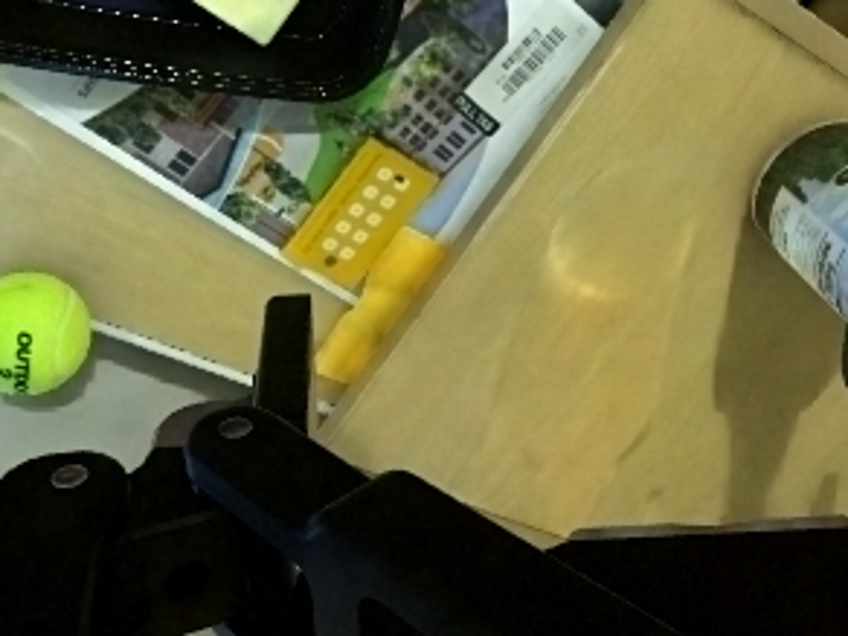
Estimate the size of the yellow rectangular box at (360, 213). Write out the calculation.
Physical size ~ 8.8 cm
Edges: (315, 272), (404, 157)
Apparent size = sqrt((404 - 315)**2 + (272 - 157)**2) = 145 px
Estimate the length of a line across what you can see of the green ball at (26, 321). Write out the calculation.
Physical size ~ 6.4 cm
Edges: (26, 273), (26, 394)
Apparent size = 394 - 273 = 121 px
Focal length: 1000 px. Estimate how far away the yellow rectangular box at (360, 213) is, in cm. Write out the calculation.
Depth = focal length * physical size / apparent size = 1000 * 8.8 / 145 = 60.7 cm
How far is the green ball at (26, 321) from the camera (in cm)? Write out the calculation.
Depth = focal length * physical size / apparent size = 1000 * 6.4 / 121 = 52.9 cm
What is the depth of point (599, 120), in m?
0.55
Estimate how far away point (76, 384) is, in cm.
70.8
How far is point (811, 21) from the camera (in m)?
0.53
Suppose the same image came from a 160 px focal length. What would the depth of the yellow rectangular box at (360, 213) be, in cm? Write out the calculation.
Depth = focal length * physical size / apparent size = 160 * 8.8 / 145 = 9.7 cm
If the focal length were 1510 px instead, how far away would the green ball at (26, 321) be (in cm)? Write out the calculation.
Depth = focal length * physical size / apparent size = 1510 * 6.4 / 121 = 79.9 cm
